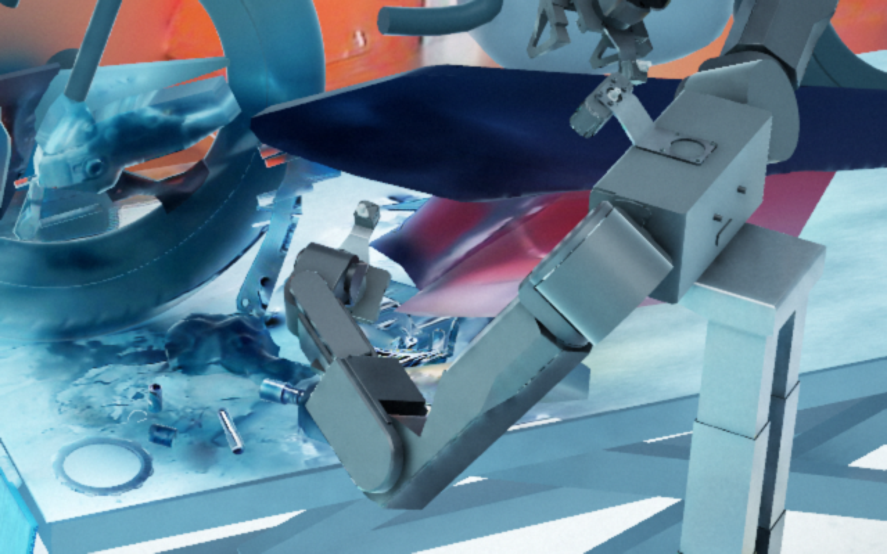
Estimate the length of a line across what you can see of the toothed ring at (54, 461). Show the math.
Physical size ≈ 11.9 cm
Edges: (51, 466), (152, 466)
Size in the image = 152 − 51 = 101 px
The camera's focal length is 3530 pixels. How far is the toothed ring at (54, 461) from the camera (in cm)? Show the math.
Depth = focal length × physical size ÷ size in the image = 3530 × 11.9 ÷ 101 = 415.9 cm
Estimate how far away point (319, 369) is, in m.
4.088
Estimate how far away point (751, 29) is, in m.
4.135
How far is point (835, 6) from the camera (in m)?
4.212
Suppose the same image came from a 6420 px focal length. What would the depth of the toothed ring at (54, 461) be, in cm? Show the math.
Depth = focal length × physical size ÷ size in the image = 6420 × 11.9 ÷ 101 = 756.4 cm
